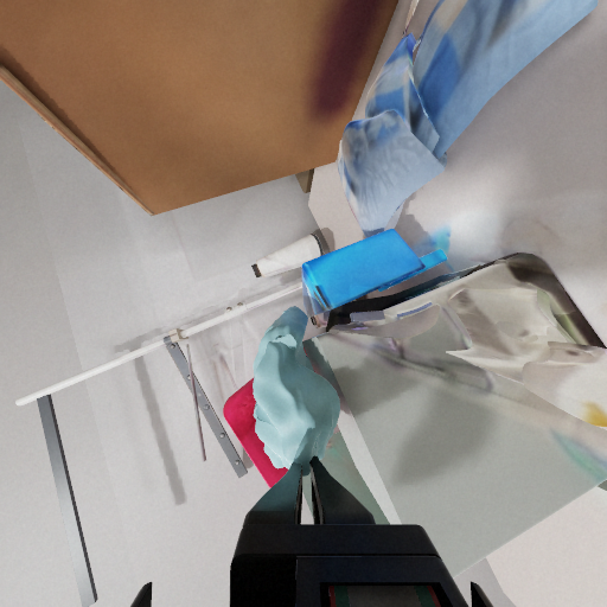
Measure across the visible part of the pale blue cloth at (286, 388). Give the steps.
True size ≈ 11.6 cm
Edge pixels: (264, 332), (313, 456)
Size in pixels = sqrt((313 - 264)^2 + (456 - 332)^2) = 133 px
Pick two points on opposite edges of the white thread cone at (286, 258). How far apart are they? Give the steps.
True size ≈ 17.8 cm
Edge pixels: (255, 274), (317, 244)
Size in pixels = sqrt((317 - 255)^2 + (274 - 244)^2) = 69 px
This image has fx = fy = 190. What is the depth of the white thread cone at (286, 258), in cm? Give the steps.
Depth = focal length * true size / size in pixels = 190 * 17.8 / 69 = 49.0 cm
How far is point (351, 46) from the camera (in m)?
0.223
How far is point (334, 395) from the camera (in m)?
0.162
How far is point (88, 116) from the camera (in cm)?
18.5
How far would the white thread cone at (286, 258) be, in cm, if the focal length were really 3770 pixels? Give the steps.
Depth = focal length * true size / size in pixels = 3770 * 17.8 / 69 = 972.6 cm
